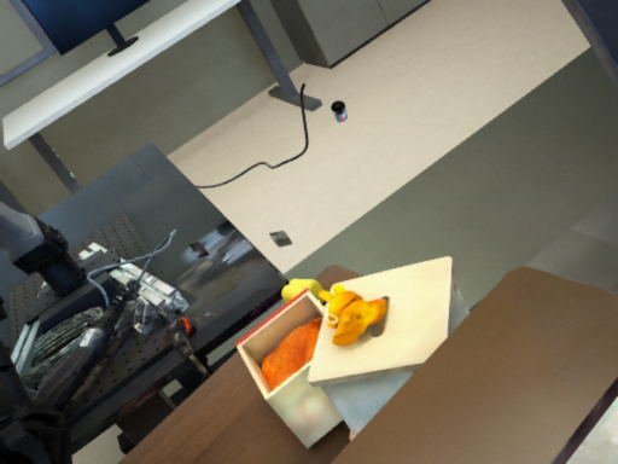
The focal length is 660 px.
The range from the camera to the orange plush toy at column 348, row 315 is 0.676 m.
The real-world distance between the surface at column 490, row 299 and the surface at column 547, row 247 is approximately 1.383 m.
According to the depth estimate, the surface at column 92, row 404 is 0.973 m from the camera.
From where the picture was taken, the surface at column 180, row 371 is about 0.970 m away.
